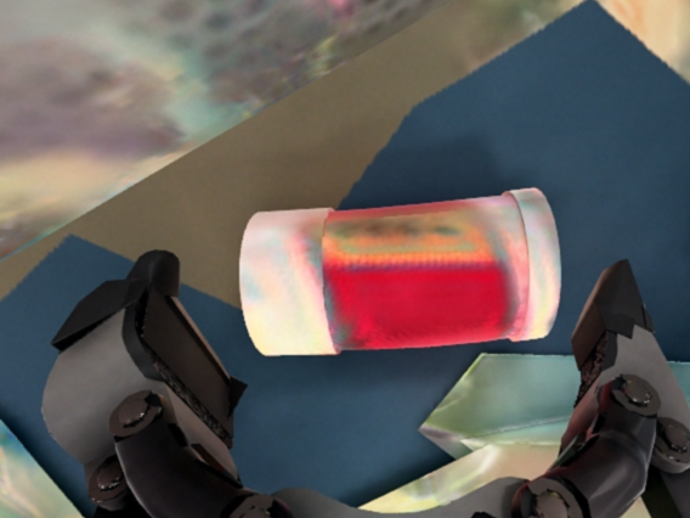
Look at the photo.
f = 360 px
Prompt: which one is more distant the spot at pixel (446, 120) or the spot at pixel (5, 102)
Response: the spot at pixel (446, 120)

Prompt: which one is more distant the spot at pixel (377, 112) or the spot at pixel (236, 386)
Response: the spot at pixel (377, 112)

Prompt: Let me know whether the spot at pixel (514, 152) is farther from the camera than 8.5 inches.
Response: nope

